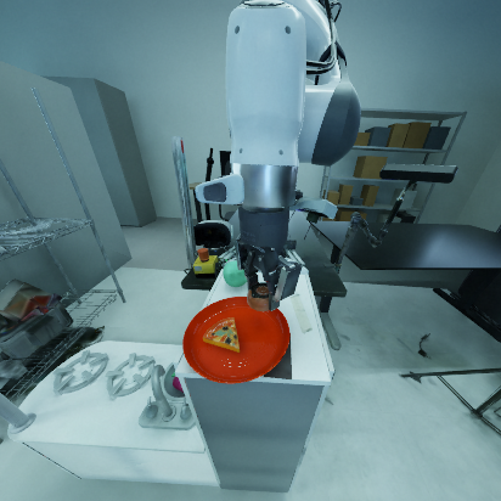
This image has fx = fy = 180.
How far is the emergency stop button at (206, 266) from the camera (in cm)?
68.4
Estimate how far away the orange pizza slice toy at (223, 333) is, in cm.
32.4
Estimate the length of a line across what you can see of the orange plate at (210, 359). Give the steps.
True size ~ 17.6 cm
Opposite edges: (188, 323), (280, 358)
Apparent size = sqrt((280 - 188)**2 + (358 - 323)**2) = 98 px
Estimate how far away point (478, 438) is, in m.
0.866
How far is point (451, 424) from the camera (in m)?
0.907
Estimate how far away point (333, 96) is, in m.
0.233
